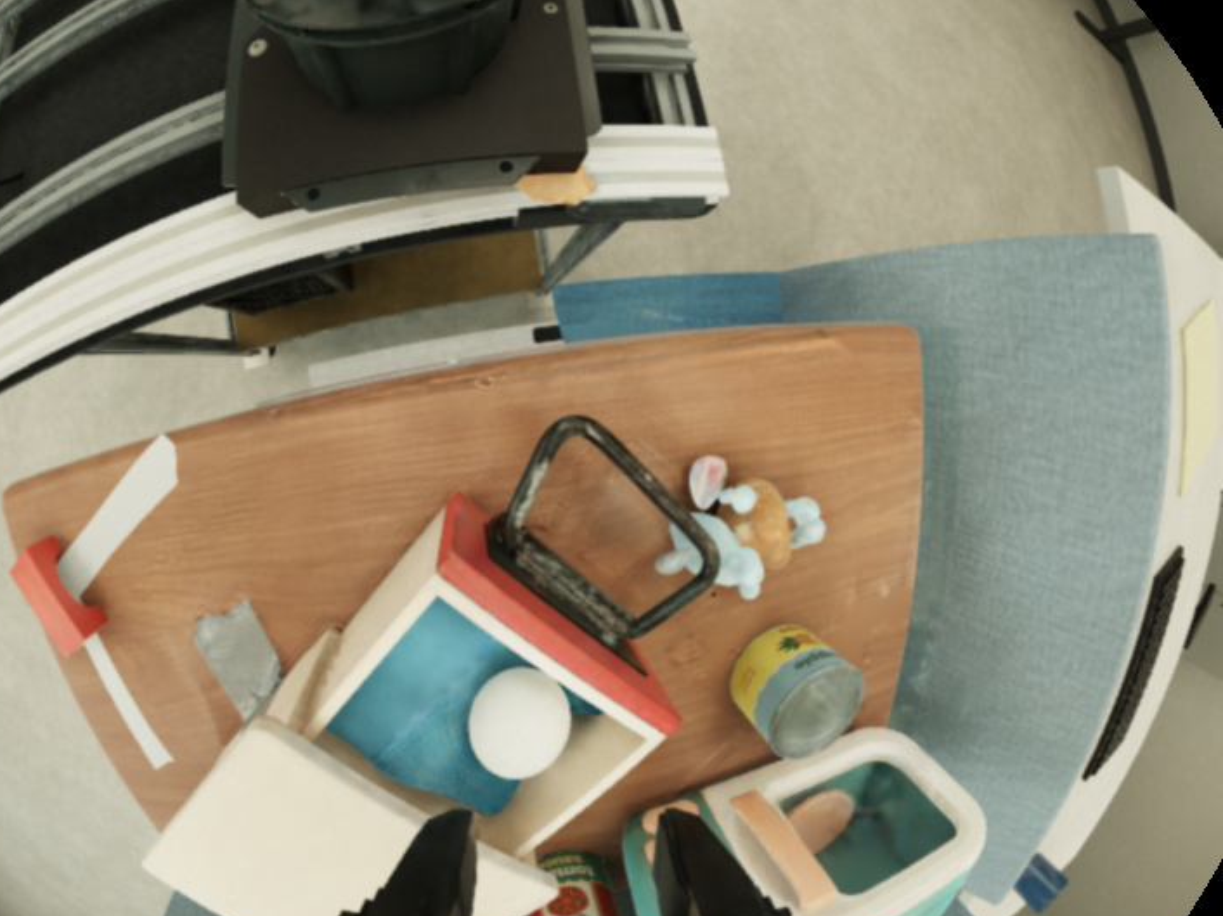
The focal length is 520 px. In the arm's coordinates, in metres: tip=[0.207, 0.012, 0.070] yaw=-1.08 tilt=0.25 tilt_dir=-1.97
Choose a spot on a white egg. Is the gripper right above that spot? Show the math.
White egg: at (499, 728)
Where the gripper would land: (531, 695)
Offset right in the picture ≈ -0.014 m
Offset up in the picture ≈ -0.011 m
Picture right, in the arm's axes = (cos(yaw), sin(yaw)) = (cos(-1.08), sin(-1.08)) = (0.471, -0.882)
Picture up, in the arm's axes = (-sin(yaw), cos(yaw)) = (0.882, 0.471)
Move = offset right · picture right + offset up · picture up = -0.014 · (0.471, -0.882) + (-0.011) · (0.882, 0.471) = (-0.016, 0.007) m
Goal = tip + move = (0.207, 0.012) + (-0.016, 0.007) = (0.191, 0.019) m
Distance to move = √((-0.016)² + 0.007²) = 0.017 m
Lined up (within 0.02 m)? 0.017 < 0.02, so yes
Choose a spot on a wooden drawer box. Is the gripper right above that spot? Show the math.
Wooden drawer box: at (324, 837)
Where the gripper would land: (531, 695)
Offset right in the picture ≈ -0.086 m
Offset up in the picture ≈ -0.044 m
Picture right, in the arm's axes = (cos(yaw), sin(yaw)) = (cos(-1.08), sin(-1.08)) = (0.471, -0.882)
Picture up, in the arm's axes = (-sin(yaw), cos(yaw)) = (0.882, 0.471)
Move = offset right · picture right + offset up · picture up = -0.086 · (0.471, -0.882) + (-0.044) · (0.882, 0.471) = (-0.079, 0.055) m
Goal = tip + move = (0.207, 0.012) + (-0.079, 0.055) = (0.128, 0.067) m
Distance to move = √((-0.079)² + 0.055²) = 0.096 m
Lined up (within 0.02 m)? 0.096 ≥ 0.02, so no
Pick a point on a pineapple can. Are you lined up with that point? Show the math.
Pineapple can: at (776, 674)
Where the gripper would land: (531, 695)
Offset right in the picture ≈ 0.134 m
Offset up in the picture ≈ -0.032 m (as if seen from straight overhead; perspective puts the point's pixel above the landing spot)
Picture right, in the arm's axes = (cos(yaw), sin(yaw)) = (cos(-1.08), sin(-1.08)) = (0.471, -0.882)
Picture up, in the arm's axes = (-sin(yaw), cos(yaw)) = (0.882, 0.471)
Move = offset right · picture right + offset up · picture up = 0.134 · (0.471, -0.882) + (-0.032) · (0.882, 0.471) = (0.035, -0.133) m
Goal = tip + move = (0.207, 0.012) + (0.035, -0.133) = (0.242, -0.121) m
Distance to move = √(0.035² + (-0.133)²) = 0.138 m
Lined up (within 0.02 m)? 0.138 ≥ 0.02, so no
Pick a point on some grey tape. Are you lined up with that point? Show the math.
Grey tape: at (241, 641)
Where the gripper would land: (531, 695)
Offset right in the picture ≈ -0.148 m
Offset up in the picture ≈ -0.010 m (as if seen from straight overhead; perspective puts the point's pixel above the landing spot)
Picture right, in the arm's axes = (cos(yaw), sin(yaw)) = (cos(-1.08), sin(-1.08)) = (0.471, -0.882)
Picture up, in the arm's axes = (-sin(yaw), cos(yaw)) = (0.882, 0.471)
Move = offset right · picture right + offset up · picture up = -0.148 · (0.471, -0.882) + (-0.010) · (0.882, 0.471) = (-0.079, 0.126) m
Goal = tip + move = (0.207, 0.012) + (-0.079, 0.126) = (0.128, 0.138) m
Distance to move = √((-0.079)² + 0.126²) = 0.149 m
Lined up (within 0.02 m)? 0.149 ≥ 0.02, so no
